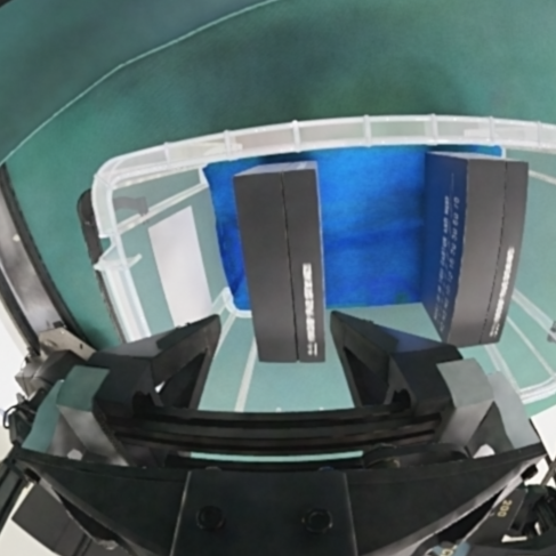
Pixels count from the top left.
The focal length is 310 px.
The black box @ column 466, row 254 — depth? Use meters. 0.176 meters
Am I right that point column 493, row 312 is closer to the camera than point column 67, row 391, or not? no
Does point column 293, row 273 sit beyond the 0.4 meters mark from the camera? no
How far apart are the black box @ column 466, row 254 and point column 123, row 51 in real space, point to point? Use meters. 0.358 meters
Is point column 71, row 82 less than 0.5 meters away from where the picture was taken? yes
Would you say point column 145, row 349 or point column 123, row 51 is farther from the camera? point column 123, row 51
